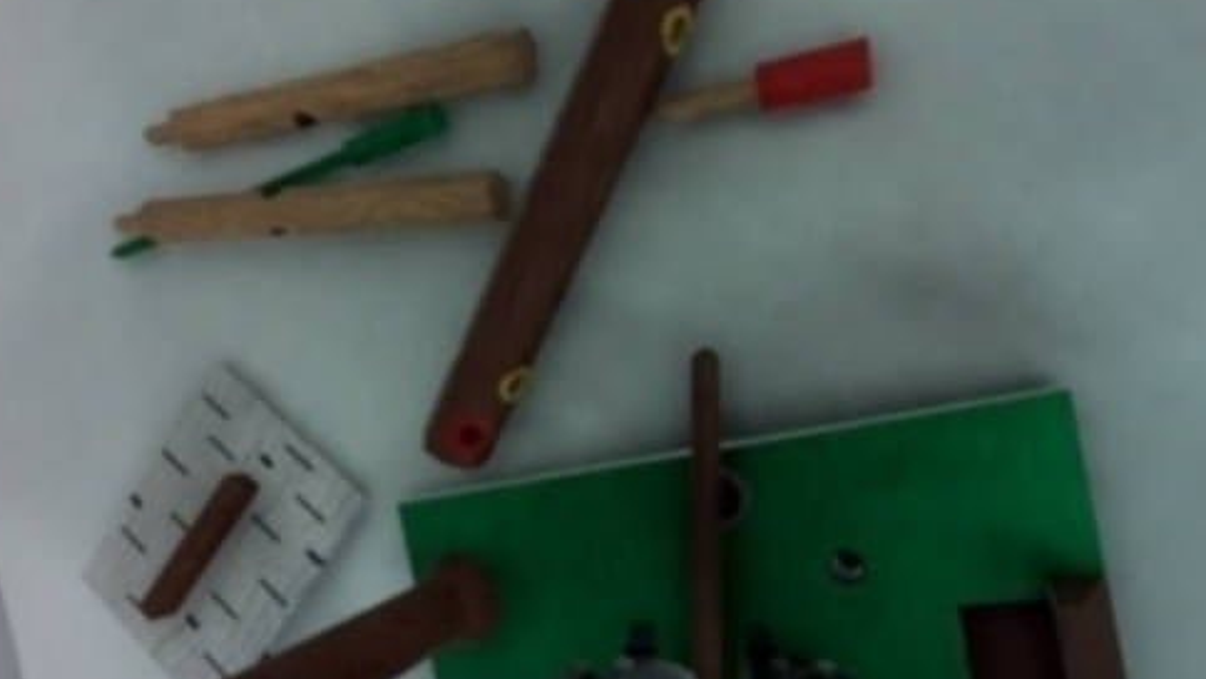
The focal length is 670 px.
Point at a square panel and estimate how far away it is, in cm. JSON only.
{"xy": [247, 476], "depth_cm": 28.7}
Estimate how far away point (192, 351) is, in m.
0.31
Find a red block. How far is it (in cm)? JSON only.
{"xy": [774, 75], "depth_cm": 19.4}
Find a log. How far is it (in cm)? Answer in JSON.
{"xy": [617, 83], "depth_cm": 20.1}
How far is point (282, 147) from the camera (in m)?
0.28
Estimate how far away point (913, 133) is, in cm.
19.6
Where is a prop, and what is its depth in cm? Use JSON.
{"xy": [707, 528], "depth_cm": 20.2}
